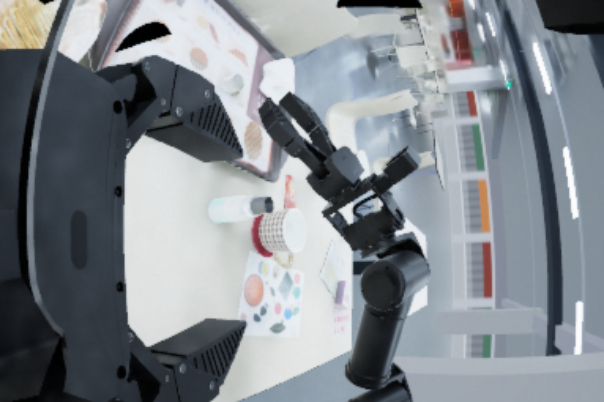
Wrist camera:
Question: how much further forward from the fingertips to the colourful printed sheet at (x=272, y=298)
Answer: roughly 389 millimeters

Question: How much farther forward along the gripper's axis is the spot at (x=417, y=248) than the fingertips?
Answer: roughly 363 millimeters

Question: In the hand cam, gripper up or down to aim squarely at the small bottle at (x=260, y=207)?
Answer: up

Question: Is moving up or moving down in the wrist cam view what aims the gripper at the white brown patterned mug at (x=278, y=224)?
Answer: up

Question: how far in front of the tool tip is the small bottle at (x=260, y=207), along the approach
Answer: roughly 215 millimeters

